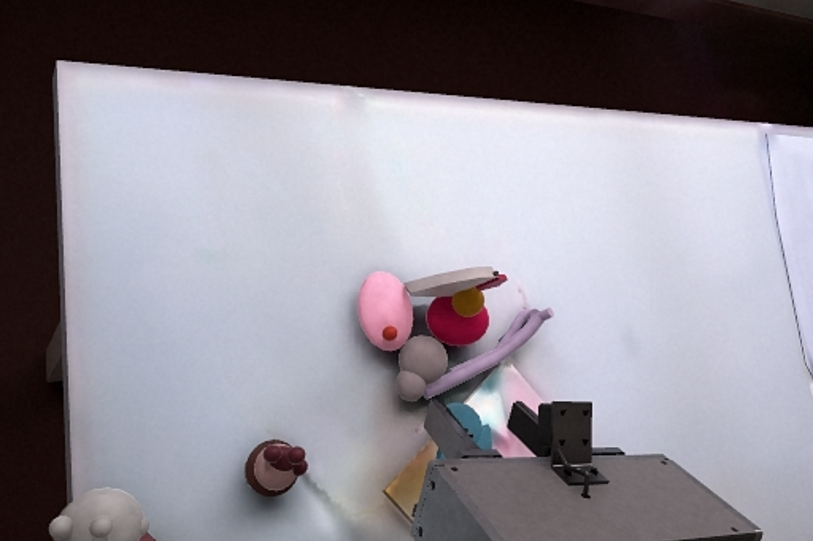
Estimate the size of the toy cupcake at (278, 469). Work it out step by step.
Real size ≈ 3.1 cm
Opposite edges: (256, 447), (293, 484)
Size in the image = √((293 − 256)² + (484 − 447)²) = 52 px
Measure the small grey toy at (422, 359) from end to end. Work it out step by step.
Real size ≈ 4.2 cm
Opposite edges: (397, 386), (440, 342)
Size in the image = √((440 − 397)² + (386 − 342)²) = 62 px
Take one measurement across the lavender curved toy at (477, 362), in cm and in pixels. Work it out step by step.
Real size ≈ 10.3 cm
Opposite edges: (437, 394), (548, 307)
Size in the image = √((548 − 437)² + (394 − 307)²) = 141 px
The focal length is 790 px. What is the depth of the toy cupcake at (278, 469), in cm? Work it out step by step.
Distance = focal length × real size ÷ size in the image = 790 × 3.1 ÷ 52 = 47.1 cm
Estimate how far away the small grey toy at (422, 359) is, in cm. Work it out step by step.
Distance = focal length × real size ÷ size in the image = 790 × 4.2 ÷ 62 = 53.5 cm
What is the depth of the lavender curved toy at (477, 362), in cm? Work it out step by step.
Distance = focal length × real size ÷ size in the image = 790 × 10.3 ÷ 141 = 57.7 cm
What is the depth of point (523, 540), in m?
0.35
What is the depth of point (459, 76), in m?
1.65
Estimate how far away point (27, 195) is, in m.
1.13
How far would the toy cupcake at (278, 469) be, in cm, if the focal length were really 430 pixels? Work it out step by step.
Distance = focal length × real size ÷ size in the image = 430 × 3.1 ÷ 52 = 25.6 cm
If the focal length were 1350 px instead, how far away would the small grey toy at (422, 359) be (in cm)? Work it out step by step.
Distance = focal length × real size ÷ size in the image = 1350 × 4.2 ÷ 62 = 91.5 cm
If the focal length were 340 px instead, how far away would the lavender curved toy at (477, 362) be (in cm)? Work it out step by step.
Distance = focal length × real size ÷ size in the image = 340 × 10.3 ÷ 141 = 24.8 cm
